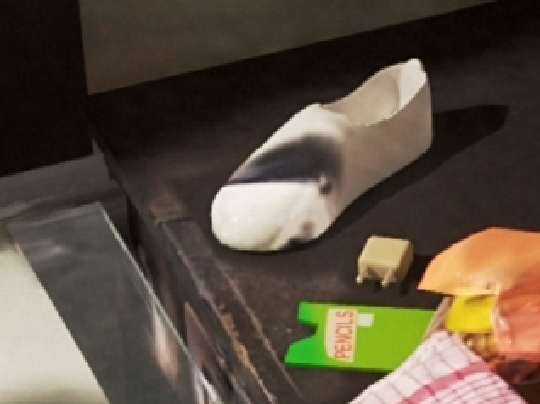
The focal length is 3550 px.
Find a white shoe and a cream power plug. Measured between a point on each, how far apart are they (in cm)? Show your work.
White shoe: pixel (303, 192), depth ≈ 256.2 cm
Cream power plug: pixel (393, 262), depth ≈ 251.6 cm
Difference in the image plane ≈ 8.4 cm
Depth difference = 256.2 - 251.6 = 4.6 cm
Straight-line distance = sqrt(difference in the image plane^2 + depth difference^2) = sqrt(8.4^2 + 4.6^2) = 9.6 cm
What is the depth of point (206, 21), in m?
2.786
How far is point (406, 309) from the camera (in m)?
2.491
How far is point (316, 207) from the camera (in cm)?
256.7
